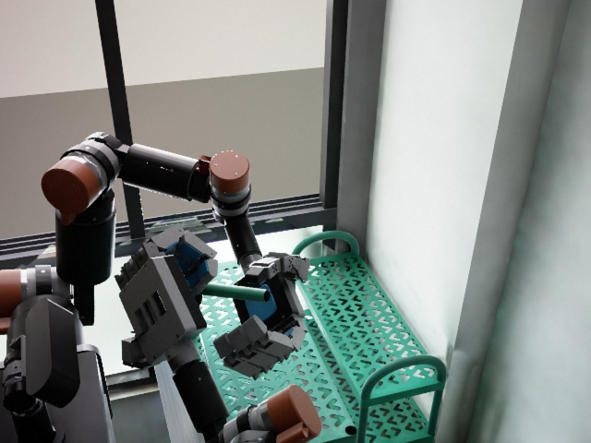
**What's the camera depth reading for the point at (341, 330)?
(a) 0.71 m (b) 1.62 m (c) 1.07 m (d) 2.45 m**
b

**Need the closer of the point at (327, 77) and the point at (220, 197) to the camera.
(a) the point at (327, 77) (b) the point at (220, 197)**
b

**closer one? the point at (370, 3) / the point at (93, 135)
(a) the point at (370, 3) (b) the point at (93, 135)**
b

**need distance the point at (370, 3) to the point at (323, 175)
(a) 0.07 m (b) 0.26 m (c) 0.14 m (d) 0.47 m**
d

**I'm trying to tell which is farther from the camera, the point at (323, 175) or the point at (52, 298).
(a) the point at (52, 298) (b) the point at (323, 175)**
b

